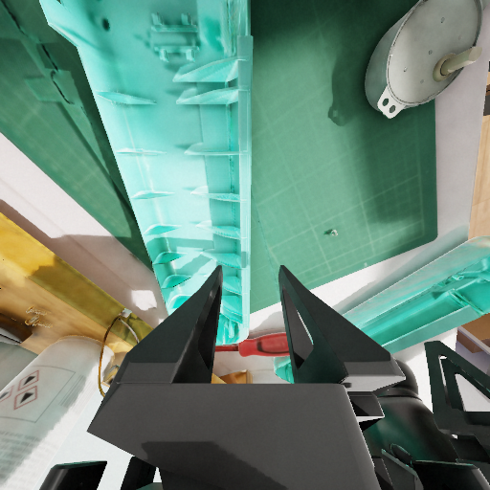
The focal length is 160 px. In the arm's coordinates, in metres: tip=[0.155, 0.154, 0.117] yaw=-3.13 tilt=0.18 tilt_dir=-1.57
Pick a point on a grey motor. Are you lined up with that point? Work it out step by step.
Grey motor: pixel (441, 44)
Where the gripper would land: (249, 254)
Gap right in the image ≈ 0.109 m
Gap up in the image ≈ 0.136 m
Image right, in the arm's axes = (cos(yaw), sin(yaw)) = (cos(-3.13), sin(-3.13)) = (-1.000, -0.012)
Image up, in the arm's axes = (-sin(yaw), cos(yaw)) = (0.012, -1.000)
Move = gap right × image right + gap up × image up = 0.109 × (-1.000, -0.012) + 0.136 × (0.012, -1.000) = (-0.107, -0.137) m
Target = tip + move = (0.155, 0.154) + (-0.107, -0.137) = (0.048, 0.017) m
Length of the move = √((-0.107)² + (-0.137)²) = 0.174 m
Lined up (within 0.02 m)? 0.174 ≥ 0.02, so no
